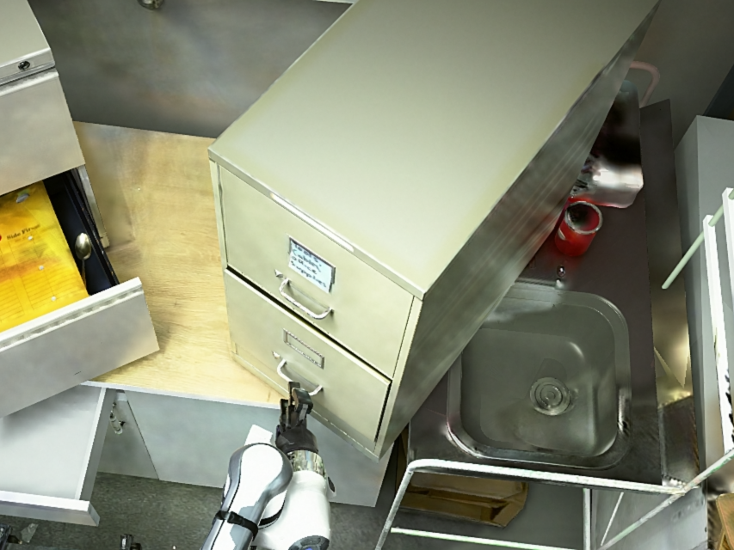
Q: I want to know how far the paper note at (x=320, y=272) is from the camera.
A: ~1.49 m.
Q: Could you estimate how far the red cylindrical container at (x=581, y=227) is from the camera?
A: ~2.20 m.
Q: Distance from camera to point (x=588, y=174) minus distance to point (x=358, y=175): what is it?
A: ~0.83 m.
